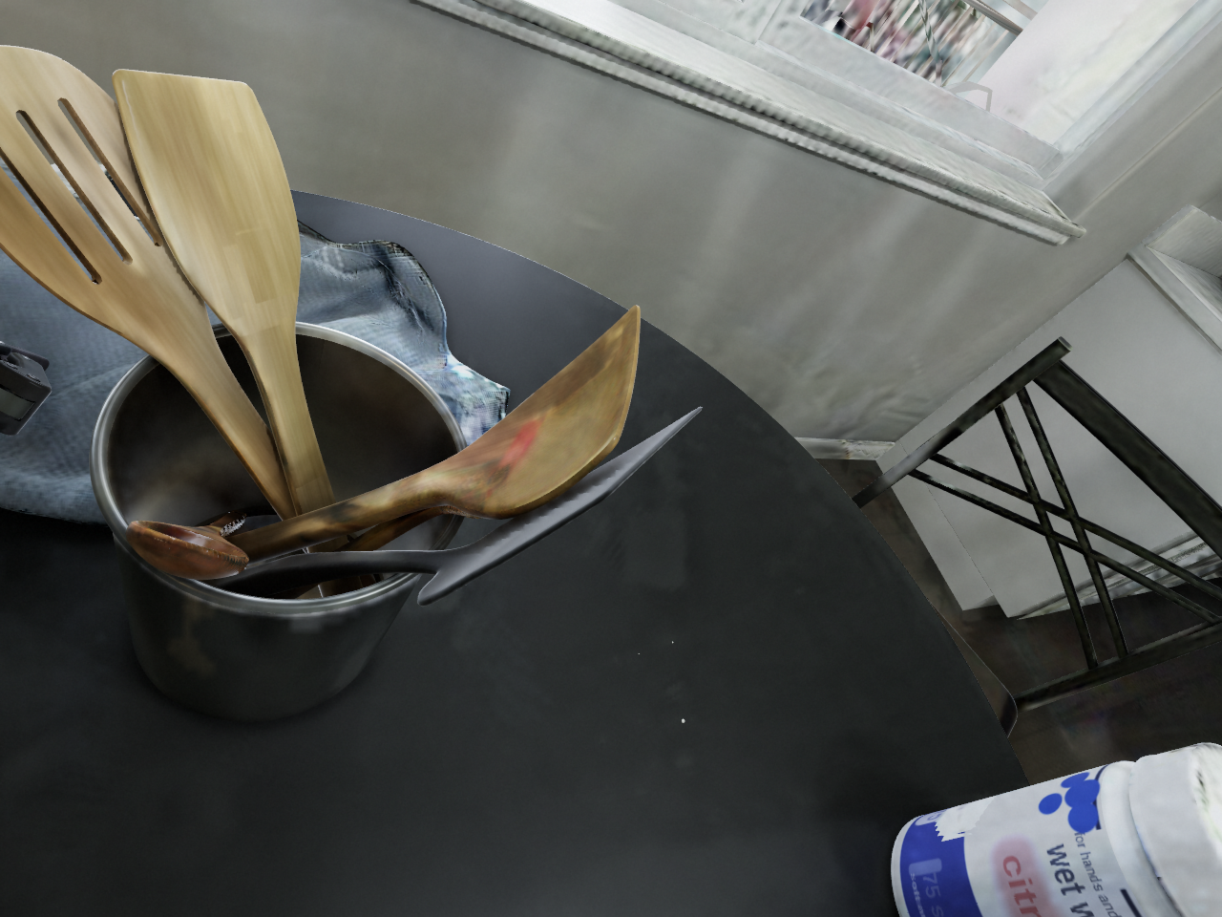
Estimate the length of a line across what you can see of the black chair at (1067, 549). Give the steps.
Real size ≈ 44.7 cm
Opposite edges: (972, 405), (1145, 669)
Size in the image = √((1145 - 972)² + (669 - 405)²) = 316 px
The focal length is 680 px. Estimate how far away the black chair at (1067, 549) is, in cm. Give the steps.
Depth = focal length · real size / size in the image = 680 · 44.7 / 316 = 96.2 cm
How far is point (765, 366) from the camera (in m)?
1.584
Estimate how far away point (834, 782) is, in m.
0.499
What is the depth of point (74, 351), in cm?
41.3
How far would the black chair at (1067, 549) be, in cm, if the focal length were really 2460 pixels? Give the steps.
Depth = focal length · real size / size in the image = 2460 · 44.7 / 316 = 348.0 cm
